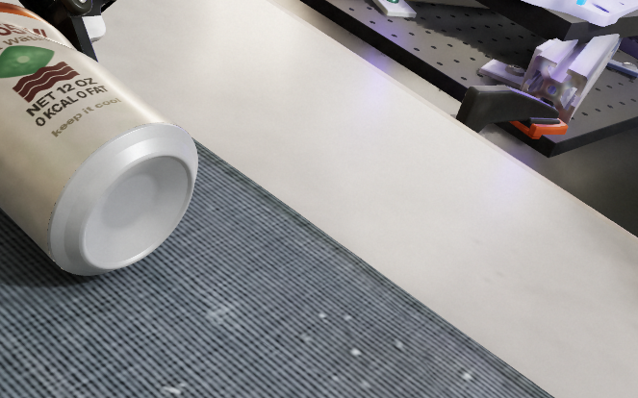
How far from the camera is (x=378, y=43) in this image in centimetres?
70.9

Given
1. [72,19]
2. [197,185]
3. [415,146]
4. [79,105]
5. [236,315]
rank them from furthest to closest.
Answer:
[415,146]
[197,185]
[72,19]
[236,315]
[79,105]

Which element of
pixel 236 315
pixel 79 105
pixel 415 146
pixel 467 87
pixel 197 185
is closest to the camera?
pixel 79 105

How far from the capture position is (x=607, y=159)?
2.184ft

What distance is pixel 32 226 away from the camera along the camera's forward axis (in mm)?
293

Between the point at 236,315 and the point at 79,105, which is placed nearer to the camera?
the point at 79,105

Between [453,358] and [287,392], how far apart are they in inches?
3.23

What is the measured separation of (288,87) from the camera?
1.765 ft

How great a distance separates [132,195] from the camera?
0.310m

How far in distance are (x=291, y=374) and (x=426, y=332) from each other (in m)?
0.074

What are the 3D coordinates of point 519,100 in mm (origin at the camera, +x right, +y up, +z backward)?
(142, 70, -609)

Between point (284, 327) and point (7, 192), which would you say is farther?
point (284, 327)

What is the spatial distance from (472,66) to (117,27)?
30.7 cm

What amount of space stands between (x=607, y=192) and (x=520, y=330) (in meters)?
0.254

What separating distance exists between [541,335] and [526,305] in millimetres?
22

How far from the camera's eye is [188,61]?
1.723 ft

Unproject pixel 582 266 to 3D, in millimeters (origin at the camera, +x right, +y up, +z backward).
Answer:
(141, -36, -462)

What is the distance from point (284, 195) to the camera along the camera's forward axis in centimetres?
42.7

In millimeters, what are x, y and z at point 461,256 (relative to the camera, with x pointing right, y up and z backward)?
(71, -29, -432)

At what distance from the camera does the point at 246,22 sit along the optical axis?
611mm

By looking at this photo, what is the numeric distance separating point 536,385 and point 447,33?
46.8 cm

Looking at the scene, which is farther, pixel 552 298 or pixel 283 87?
pixel 283 87

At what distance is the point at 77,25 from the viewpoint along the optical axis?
35.8 cm
